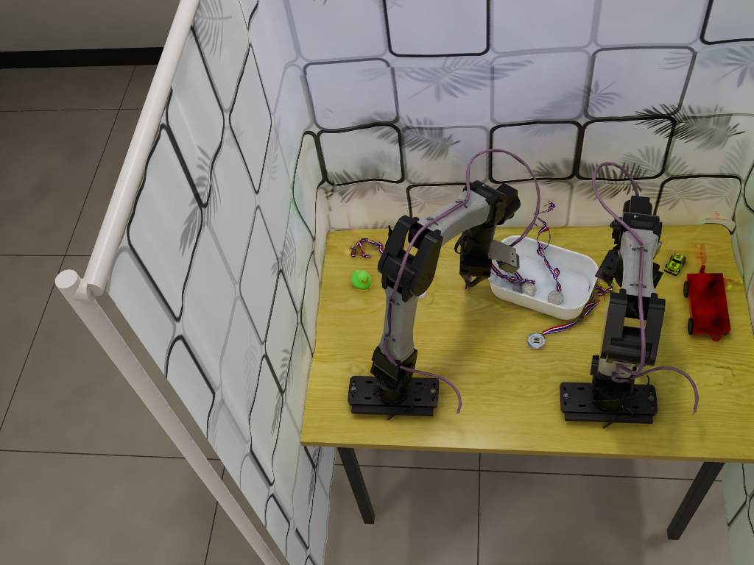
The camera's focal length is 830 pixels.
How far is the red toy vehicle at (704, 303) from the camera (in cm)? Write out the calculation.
Actual size ≈ 8.4 cm
Opposite edges: (688, 306), (726, 300)
Apparent size = √((726 - 688)² + (306 - 300)²) = 38 px
Distance = focal length × actual size / apparent size = 830 × 8.4 / 38 = 183.5 cm
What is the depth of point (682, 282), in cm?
194.8
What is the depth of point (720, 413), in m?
1.754
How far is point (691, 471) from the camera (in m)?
2.451
